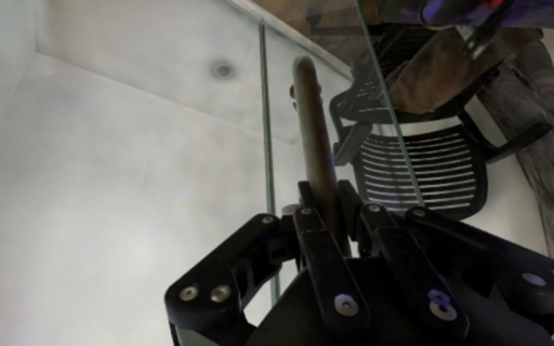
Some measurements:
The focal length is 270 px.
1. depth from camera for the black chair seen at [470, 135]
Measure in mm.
945 mm.
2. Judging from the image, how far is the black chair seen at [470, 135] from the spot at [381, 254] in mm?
1071 mm.
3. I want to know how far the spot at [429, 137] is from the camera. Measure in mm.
1024 mm.
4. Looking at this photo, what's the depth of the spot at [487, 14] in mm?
414 mm.
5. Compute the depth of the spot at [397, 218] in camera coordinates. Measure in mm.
128 mm.
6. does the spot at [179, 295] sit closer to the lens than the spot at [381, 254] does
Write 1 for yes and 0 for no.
1
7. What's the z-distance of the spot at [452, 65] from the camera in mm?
823 mm.
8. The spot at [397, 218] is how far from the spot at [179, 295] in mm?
100 mm.
